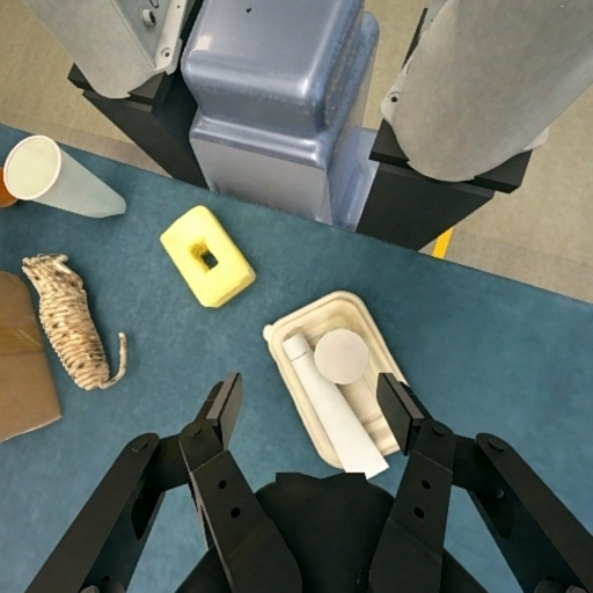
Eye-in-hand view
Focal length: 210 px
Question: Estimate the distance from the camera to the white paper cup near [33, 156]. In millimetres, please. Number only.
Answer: 251

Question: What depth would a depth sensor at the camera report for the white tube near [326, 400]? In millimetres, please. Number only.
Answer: 227

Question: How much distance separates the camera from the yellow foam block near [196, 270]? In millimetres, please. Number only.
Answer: 259

